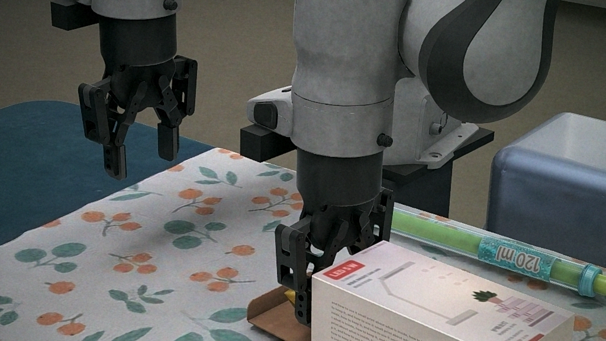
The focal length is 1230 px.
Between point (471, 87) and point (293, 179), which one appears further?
point (293, 179)

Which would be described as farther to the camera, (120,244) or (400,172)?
(400,172)

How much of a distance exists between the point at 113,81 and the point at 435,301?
38.9 centimetres

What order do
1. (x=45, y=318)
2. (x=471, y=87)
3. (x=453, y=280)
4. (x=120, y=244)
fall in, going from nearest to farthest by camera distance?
(x=471, y=87) < (x=453, y=280) < (x=45, y=318) < (x=120, y=244)

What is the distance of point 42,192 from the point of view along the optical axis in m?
1.421

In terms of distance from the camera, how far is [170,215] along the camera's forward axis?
1.370 m

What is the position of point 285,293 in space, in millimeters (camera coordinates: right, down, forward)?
(-16, 112, 1124)

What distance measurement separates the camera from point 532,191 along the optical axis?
4.862 feet

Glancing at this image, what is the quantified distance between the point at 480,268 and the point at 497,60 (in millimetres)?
389

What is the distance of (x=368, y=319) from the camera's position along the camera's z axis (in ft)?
3.389

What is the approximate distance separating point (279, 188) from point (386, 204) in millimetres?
335

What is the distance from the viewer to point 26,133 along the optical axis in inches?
62.59

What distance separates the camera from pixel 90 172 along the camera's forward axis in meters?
1.477

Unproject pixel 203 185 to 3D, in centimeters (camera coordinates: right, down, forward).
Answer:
(-11.7, 1.8, 144.8)

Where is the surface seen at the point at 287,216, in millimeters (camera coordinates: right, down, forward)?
(-17, 51, 1375)

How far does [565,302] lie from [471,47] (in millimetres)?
380

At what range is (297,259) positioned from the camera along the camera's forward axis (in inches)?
41.32

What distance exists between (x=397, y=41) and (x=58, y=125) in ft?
2.367

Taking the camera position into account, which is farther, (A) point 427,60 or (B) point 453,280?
(B) point 453,280

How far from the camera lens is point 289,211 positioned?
1.388 meters

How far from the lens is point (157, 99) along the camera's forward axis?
1.239m

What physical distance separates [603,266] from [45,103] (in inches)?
30.51

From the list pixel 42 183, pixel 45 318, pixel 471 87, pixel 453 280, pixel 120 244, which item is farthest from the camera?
pixel 42 183
